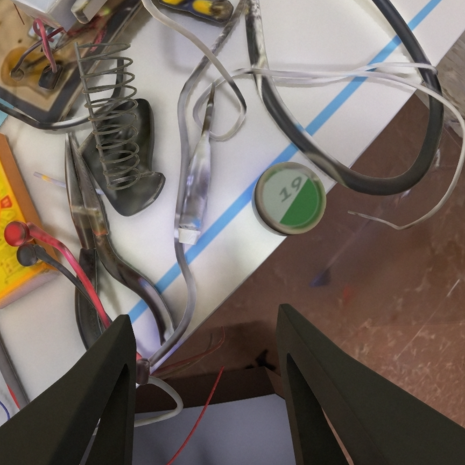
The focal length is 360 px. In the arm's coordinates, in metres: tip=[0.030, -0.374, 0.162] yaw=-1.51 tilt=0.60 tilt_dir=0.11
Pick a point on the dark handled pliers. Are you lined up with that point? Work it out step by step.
Dark handled pliers: pixel (91, 236)
Where the gripper would land if it went straight down: (209, 281)
Offset right in the image ≈ -0.083 m
Offset up in the image ≈ 0.039 m
Image right, in the arm's axes = (cos(yaw), sin(yaw)) = (cos(-1.51), sin(-1.51)) = (0.061, -0.998)
Image up, in the arm's axes = (-sin(yaw), cos(yaw)) = (0.998, 0.061)
Move = offset right × image right + offset up × image up = -0.083 × (0.061, -0.998) + 0.039 × (0.998, 0.061) = (0.034, 0.085) m
New position = tip + move = (0.030, -0.374) + (0.034, 0.085) = (0.064, -0.289) m
Length of the move = √(0.034² + 0.085²) = 0.092 m
Lined up (within 0.02 m)? 0.092 ≥ 0.02, so no
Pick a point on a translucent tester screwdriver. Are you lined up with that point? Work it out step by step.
Translucent tester screwdriver: pixel (198, 187)
Where the gripper would land if it went straight down: (209, 281)
Offset right in the image ≈ -0.003 m
Offset up in the image ≈ 0.065 m
Image right, in the arm's axes = (cos(yaw), sin(yaw)) = (cos(-1.51), sin(-1.51)) = (0.061, -0.998)
Image up, in the arm's axes = (-sin(yaw), cos(yaw)) = (0.998, 0.061)
Move = offset right × image right + offset up × image up = -0.003 × (0.061, -0.998) + 0.065 × (0.998, 0.061) = (0.065, 0.007) m
New position = tip + move = (0.030, -0.374) + (0.065, 0.007) = (0.095, -0.367) m
Length of the move = √(0.065² + 0.007²) = 0.065 m
Lined up (within 0.02 m)? 0.065 ≥ 0.02, so no
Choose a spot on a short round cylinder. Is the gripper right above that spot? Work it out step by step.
Short round cylinder: pixel (298, 199)
Where the gripper would land if it went straight down: (209, 281)
Offset right in the image ≈ 0.063 m
Offset up in the image ≈ 0.052 m
Image right, in the arm's axes = (cos(yaw), sin(yaw)) = (cos(-1.51), sin(-1.51)) = (0.061, -0.998)
Image up, in the arm's axes = (-sin(yaw), cos(yaw)) = (0.998, 0.061)
Move = offset right × image right + offset up × image up = 0.063 × (0.061, -0.998) + 0.052 × (0.998, 0.061) = (0.056, -0.060) m
New position = tip + move = (0.030, -0.374) + (0.056, -0.060) = (0.086, -0.434) m
Length of the move = √(0.056² + (-0.060)²) = 0.082 m
Lined up (within 0.02 m)? 0.082 ≥ 0.02, so no
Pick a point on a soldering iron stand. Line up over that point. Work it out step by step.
Soldering iron stand: pixel (132, 132)
Where the gripper would land if it went straight down: (209, 281)
Offset right in the image ≈ -0.047 m
Offset up in the image ≈ 0.111 m
Image right, in the arm's axes = (cos(yaw), sin(yaw)) = (cos(-1.51), sin(-1.51)) = (0.061, -0.998)
Image up, in the arm's axes = (-sin(yaw), cos(yaw)) = (0.998, 0.061)
Move = offset right × image right + offset up × image up = -0.047 × (0.061, -0.998) + 0.111 × (0.998, 0.061) = (0.108, 0.054) m
New position = tip + move = (0.030, -0.374) + (0.108, 0.054) = (0.138, -0.320) m
Length of the move = √(0.108² + 0.054²) = 0.121 m
Lined up before the move (within 0.02 m)? 0.121 ≥ 0.02, so no
